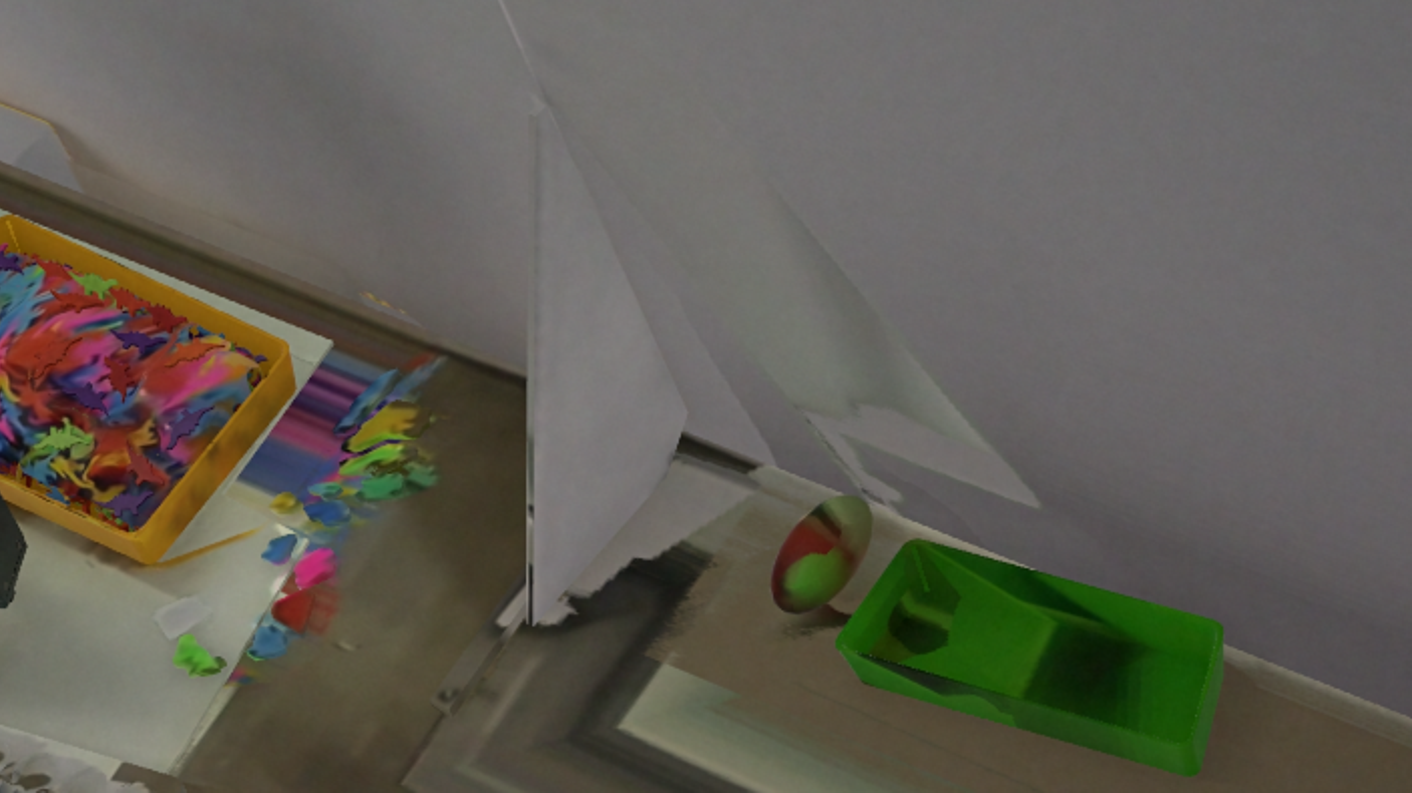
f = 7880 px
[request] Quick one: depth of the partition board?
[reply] 4.3 m
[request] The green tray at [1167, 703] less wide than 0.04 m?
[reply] no
